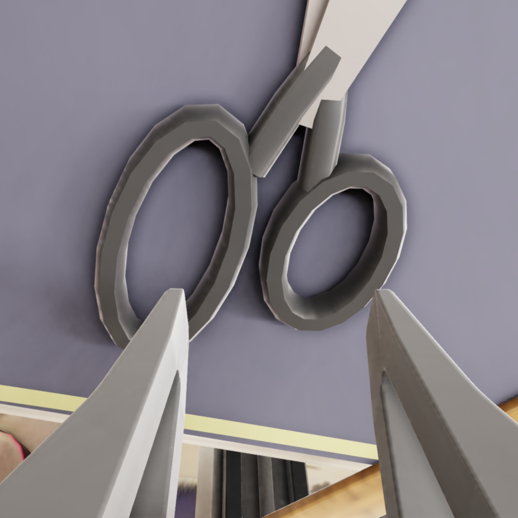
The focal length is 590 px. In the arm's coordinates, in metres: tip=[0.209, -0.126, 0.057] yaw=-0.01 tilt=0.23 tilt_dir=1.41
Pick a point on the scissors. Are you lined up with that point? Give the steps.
Scissors: at (340, 44)
Going straight down, the gripper lands at: (265, 192)
Error right in the picture ~ 0.017 m
Error up in the picture ~ 0.041 m
Picture right, in the arm's axes = (cos(yaw), sin(yaw)) = (cos(-0.01), sin(-0.01)) = (1.000, -0.010)
Picture up, in the arm's axes = (-sin(yaw), cos(yaw)) = (0.010, 1.000)
Move = error right * picture right + error up * picture up = 0.017 * (1.000, -0.010) + 0.041 * (0.010, 1.000) = (0.017, 0.041) m
Goal = tip + move = (0.209, -0.126) + (0.017, 0.041) = (0.226, -0.085) m
Length of the move = sqrt(0.017**2 + 0.041**2) = 0.044 m
Lined up (within 0.02 m)? 0.044 >= 0.02, so no
